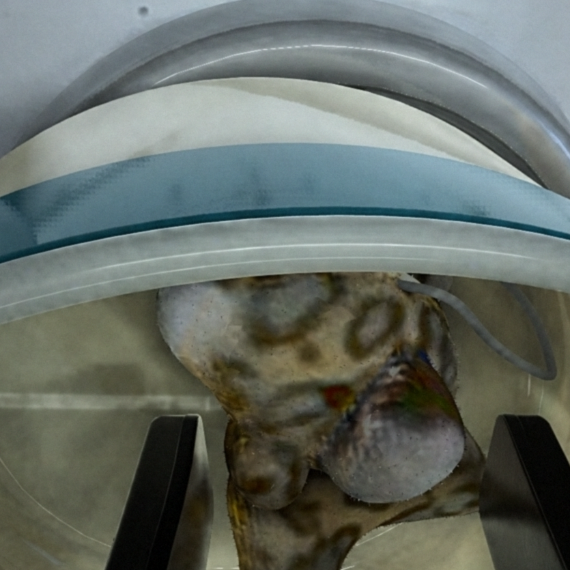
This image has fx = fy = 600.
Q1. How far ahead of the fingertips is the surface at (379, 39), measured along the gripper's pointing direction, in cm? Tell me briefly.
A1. 3.1 cm or so.

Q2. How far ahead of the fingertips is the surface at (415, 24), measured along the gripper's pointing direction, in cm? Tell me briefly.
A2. 3.6 cm or so.

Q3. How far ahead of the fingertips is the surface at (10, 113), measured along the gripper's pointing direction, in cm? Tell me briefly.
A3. 3.4 cm or so.

